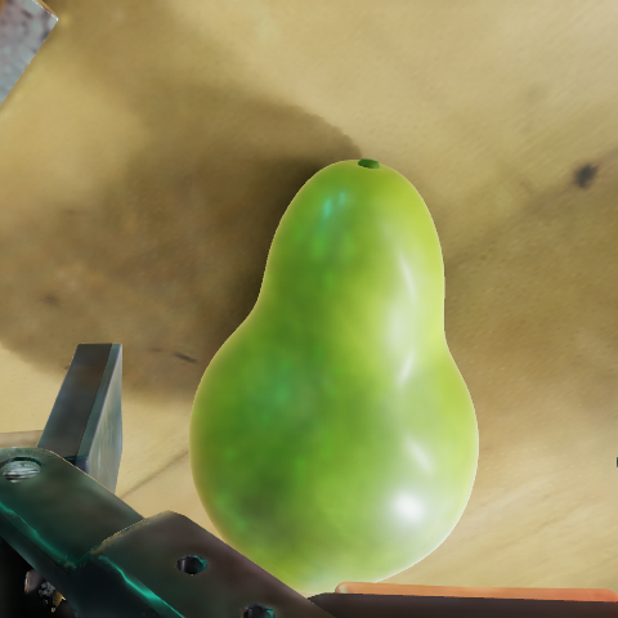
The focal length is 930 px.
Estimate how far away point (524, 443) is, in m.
0.254
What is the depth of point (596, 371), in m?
0.236
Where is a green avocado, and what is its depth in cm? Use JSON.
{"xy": [307, 438], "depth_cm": 17.9}
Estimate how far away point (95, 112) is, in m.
0.190
